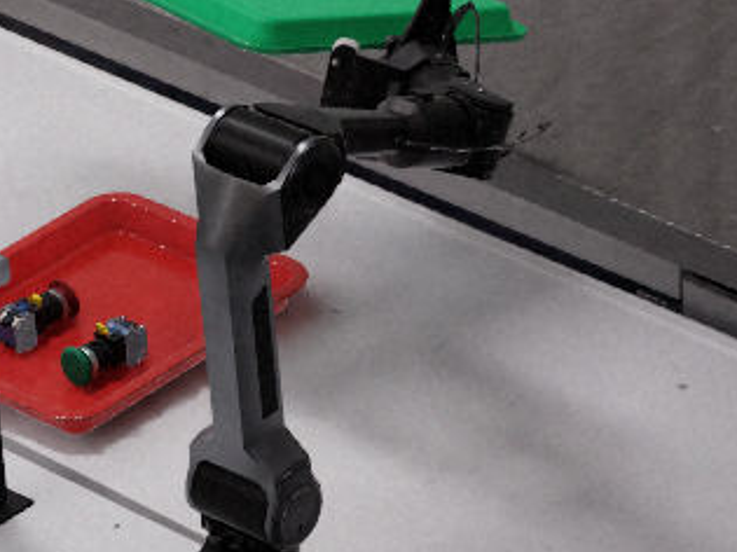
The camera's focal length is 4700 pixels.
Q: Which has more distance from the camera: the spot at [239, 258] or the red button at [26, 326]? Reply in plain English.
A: It would be the red button at [26, 326].
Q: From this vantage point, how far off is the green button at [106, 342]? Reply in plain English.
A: It's about 4.05 m away.
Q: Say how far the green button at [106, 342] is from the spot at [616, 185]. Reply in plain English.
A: approx 0.47 m
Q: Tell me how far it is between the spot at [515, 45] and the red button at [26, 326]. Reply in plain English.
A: Roughly 0.56 m in a straight line.
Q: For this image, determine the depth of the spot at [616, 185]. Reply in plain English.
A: Depth: 4.11 m.
